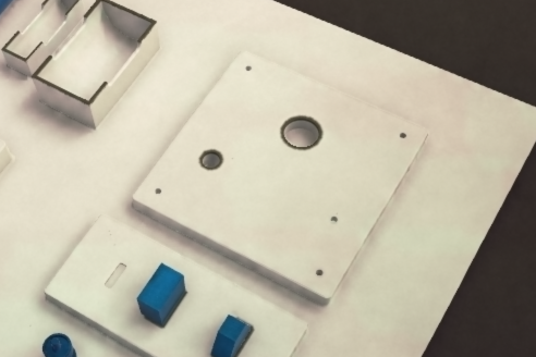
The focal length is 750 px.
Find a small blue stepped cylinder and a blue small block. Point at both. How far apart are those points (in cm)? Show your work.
Small blue stepped cylinder: at (62, 346), depth: about 34.0 cm
Blue small block: at (173, 287), depth: about 33.5 cm
Offset in the image plane: about 5.7 cm
Depth offset = 34.0 - 33.5 = 0.5 cm
Distance = sqrt(offset in the image plane^2 + depth offset^2) = sqrt(5.7^2 + 0.5^2) = 5.7 cm
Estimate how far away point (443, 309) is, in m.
0.350
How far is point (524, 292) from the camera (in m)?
0.358
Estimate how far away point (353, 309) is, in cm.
35.3
